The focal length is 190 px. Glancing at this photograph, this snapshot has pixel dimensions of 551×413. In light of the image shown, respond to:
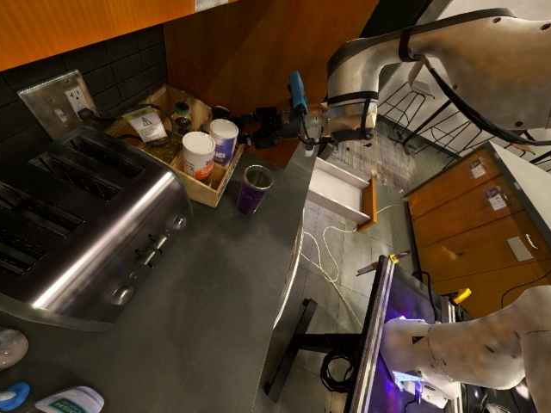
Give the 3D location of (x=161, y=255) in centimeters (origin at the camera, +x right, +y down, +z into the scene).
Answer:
(-26.3, 11.3, 43.1)

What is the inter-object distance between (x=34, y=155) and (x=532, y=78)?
26.75 inches

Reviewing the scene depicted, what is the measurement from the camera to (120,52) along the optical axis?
0.45 m

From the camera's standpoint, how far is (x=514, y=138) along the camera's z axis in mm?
203

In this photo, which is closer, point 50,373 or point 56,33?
point 56,33

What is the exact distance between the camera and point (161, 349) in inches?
15.41

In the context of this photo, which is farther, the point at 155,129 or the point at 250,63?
the point at 250,63

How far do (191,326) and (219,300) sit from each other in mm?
78

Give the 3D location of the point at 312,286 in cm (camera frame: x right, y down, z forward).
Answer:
(27.6, 61.8, 149.1)

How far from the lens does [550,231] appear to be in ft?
3.95

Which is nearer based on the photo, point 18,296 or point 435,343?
point 18,296

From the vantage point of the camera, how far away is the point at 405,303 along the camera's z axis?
68.5 centimetres

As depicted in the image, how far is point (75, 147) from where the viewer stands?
0.36 metres

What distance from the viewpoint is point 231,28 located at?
1.600 feet

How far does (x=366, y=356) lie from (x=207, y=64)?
0.94m

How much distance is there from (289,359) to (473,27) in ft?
4.64

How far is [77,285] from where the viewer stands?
258 millimetres
